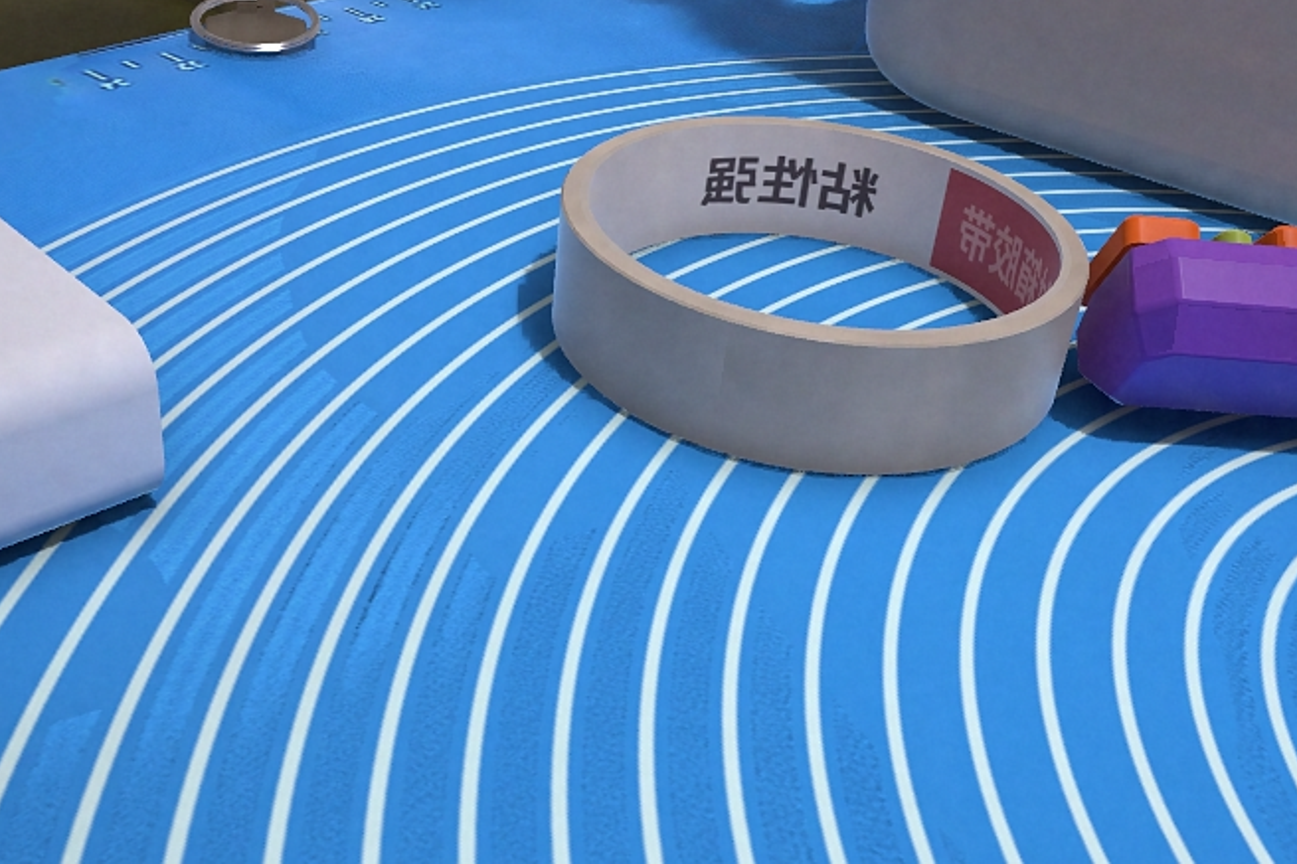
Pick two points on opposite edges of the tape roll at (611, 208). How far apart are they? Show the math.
True size ≈ 7.8 cm
Opposite edges: (556, 253), (1071, 338)
Size in the image = √((1071 − 556)² + (338 − 253)²) = 522 px
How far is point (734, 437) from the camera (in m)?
0.212
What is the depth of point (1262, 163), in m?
0.301
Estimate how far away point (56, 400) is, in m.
0.171
